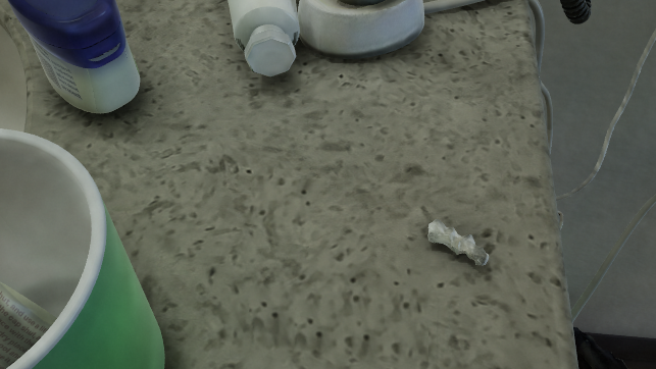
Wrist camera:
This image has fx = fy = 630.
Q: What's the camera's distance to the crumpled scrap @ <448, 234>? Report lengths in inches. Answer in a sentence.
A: The camera is separated from the crumpled scrap @ <448, 234> by 9.3 inches.
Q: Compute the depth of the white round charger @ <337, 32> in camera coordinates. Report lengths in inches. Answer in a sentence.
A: The white round charger @ <337, 32> sits 11.3 inches from the camera.
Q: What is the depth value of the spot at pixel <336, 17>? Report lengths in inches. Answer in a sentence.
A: The spot at pixel <336, 17> has a depth from the camera of 11.1 inches.
